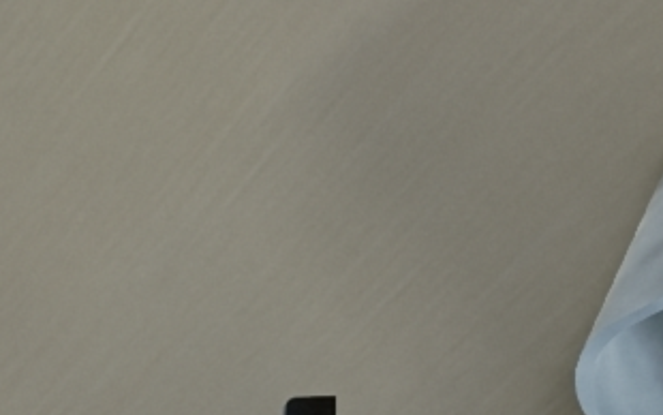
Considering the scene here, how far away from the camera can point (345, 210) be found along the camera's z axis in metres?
0.577

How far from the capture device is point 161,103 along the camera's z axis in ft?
1.908

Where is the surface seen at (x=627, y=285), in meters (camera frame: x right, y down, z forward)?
(0.107, 0.028, 0.410)

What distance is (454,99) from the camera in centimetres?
53.2

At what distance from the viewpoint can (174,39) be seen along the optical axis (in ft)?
1.846

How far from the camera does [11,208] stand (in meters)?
0.641

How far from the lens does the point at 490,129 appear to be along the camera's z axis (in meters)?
0.533

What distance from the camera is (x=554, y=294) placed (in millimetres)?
563

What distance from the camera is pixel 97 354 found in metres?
0.670

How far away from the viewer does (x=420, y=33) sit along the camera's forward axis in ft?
1.713
